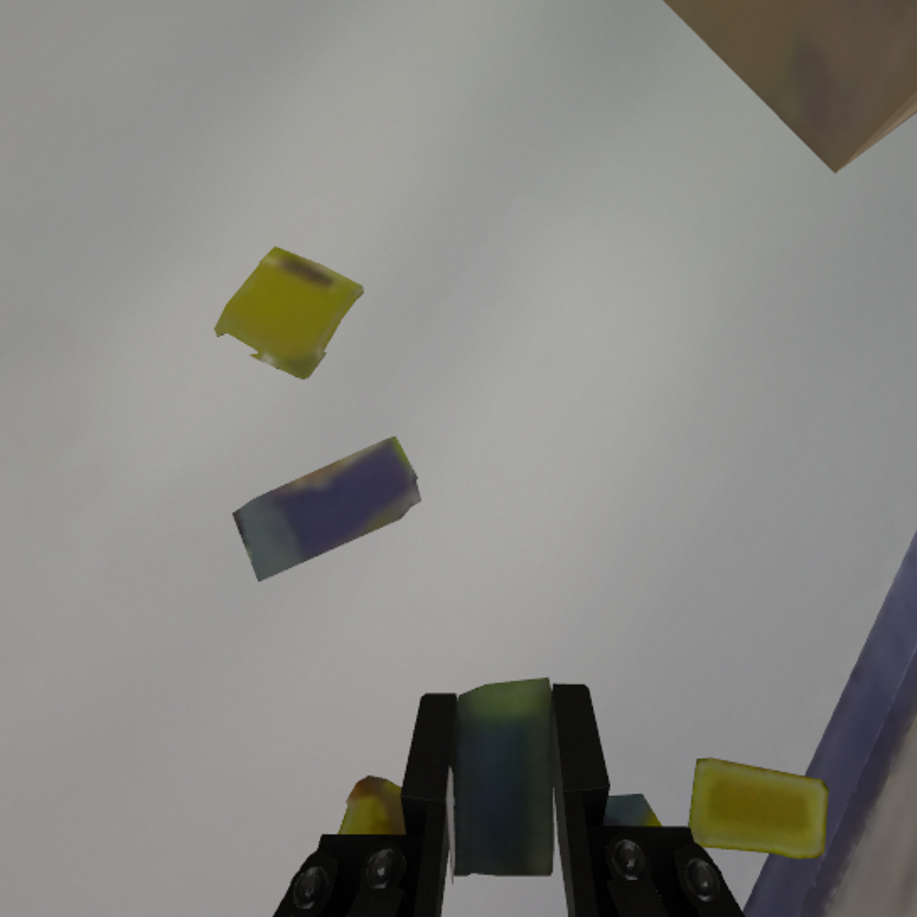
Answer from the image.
The purple rectangular block at (x=358, y=477) has a width of 2.5 centimeters.
The span of the purple rectangular block at (x=358, y=477) along its longest direction is 5.6 centimeters.
A gripper closing on the yellow plastic chip at (x=307, y=317) needs an opening of about 3.6 centimeters.
